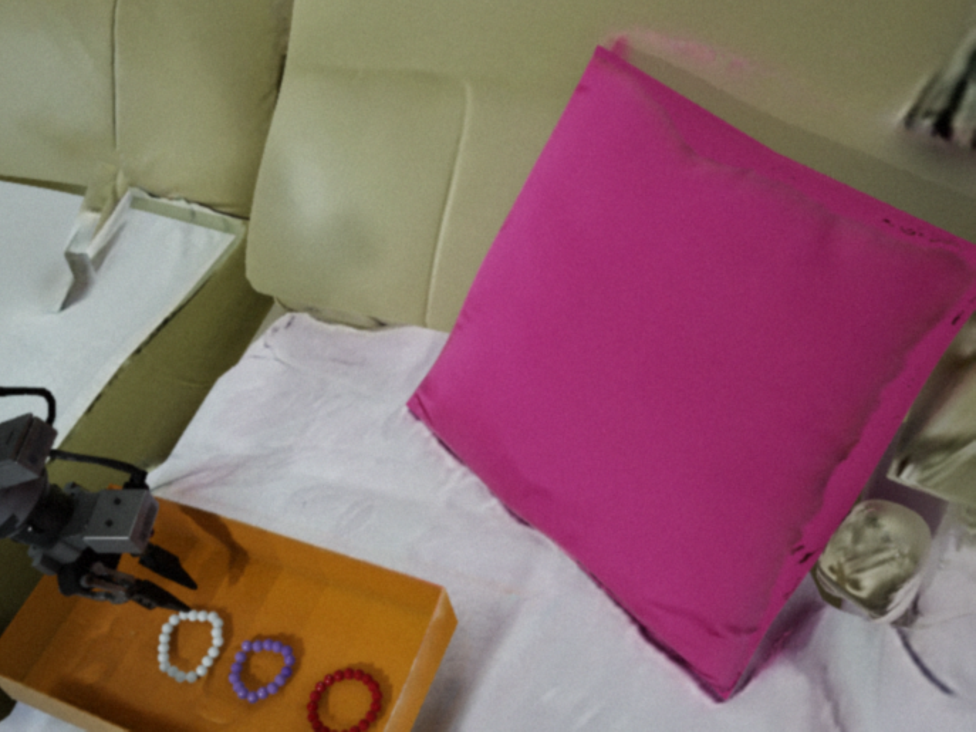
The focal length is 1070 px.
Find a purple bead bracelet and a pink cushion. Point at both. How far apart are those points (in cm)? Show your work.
Purple bead bracelet: pixel (240, 694), depth ≈ 91.7 cm
Pink cushion: pixel (634, 427), depth ≈ 88.5 cm
Offset across the image ≈ 40.4 cm
Depth offset = 91.7 − 88.5 = 3.2 cm
Total distance = √(offset across the image² + depth offset²) = √(40.4² + 3.2²) = 40.5 cm
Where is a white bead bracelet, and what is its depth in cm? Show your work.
Pixel: (215, 634)
Edge pixels: (159, 646), (219, 646)
Size in the image = 219 − 159 = 60 px
Real size ≈ 5.7 cm
Depth = focal length × real size ÷ size in the image = 1070 × 5.7 ÷ 60 = 101.7 cm
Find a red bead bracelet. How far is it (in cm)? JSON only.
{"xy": [316, 728], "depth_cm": 88.6}
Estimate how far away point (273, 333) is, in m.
1.237
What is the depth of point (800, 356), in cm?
85.1
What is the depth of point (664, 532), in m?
0.881
